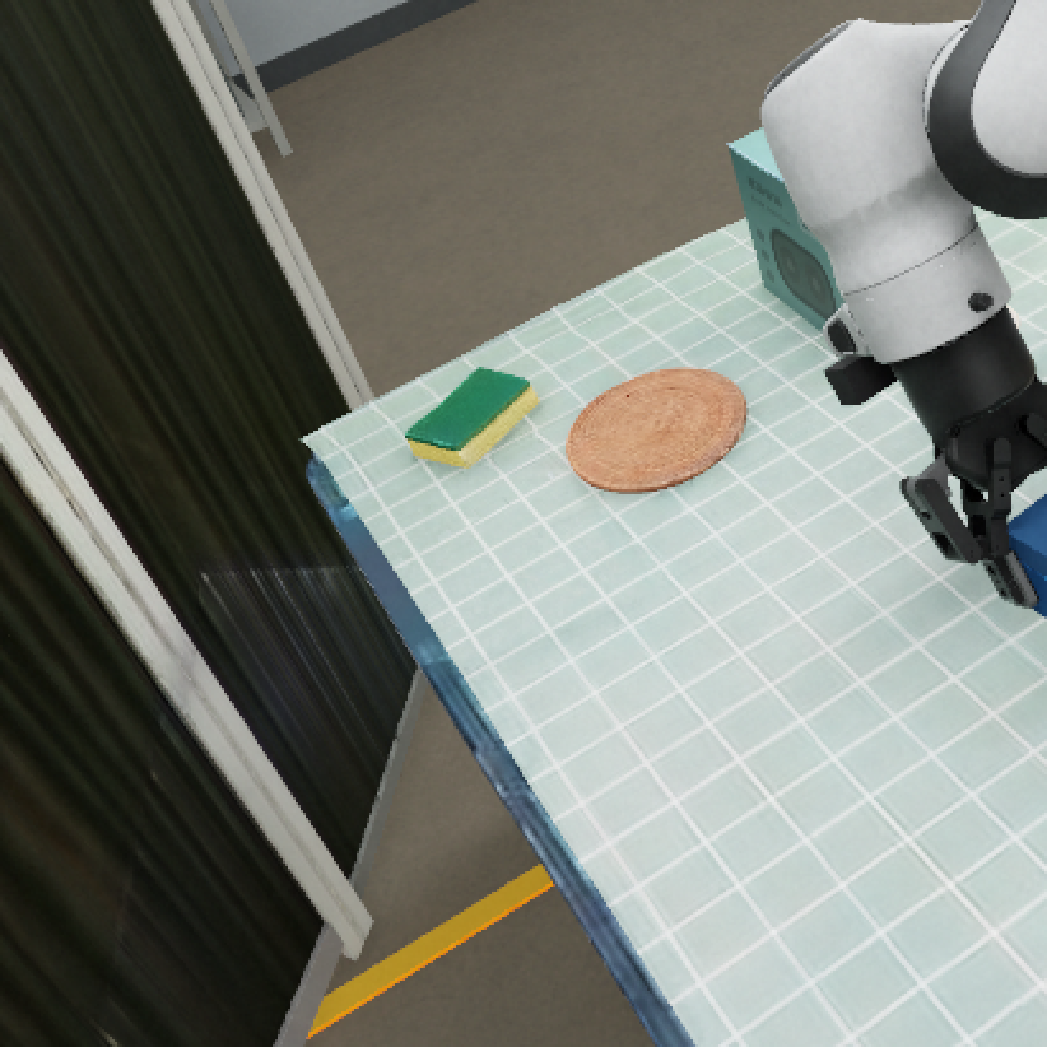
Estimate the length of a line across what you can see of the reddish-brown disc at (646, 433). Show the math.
Real size ≈ 15.7 cm
Edges: (568, 460), (746, 401)
Size in the image = sqrt((746 - 568)^2 + (460 - 401)^2) = 188 px
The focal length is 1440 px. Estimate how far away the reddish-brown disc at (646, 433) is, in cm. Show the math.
Distance from the camera = focal length * real size / size in the image = 1440 * 15.7 / 188 = 120.3 cm
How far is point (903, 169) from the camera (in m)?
0.78
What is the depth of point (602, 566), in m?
1.10
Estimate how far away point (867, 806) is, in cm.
87.3
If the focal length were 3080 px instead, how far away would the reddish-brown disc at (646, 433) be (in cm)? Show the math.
Distance from the camera = focal length * real size / size in the image = 3080 * 15.7 / 188 = 257.2 cm
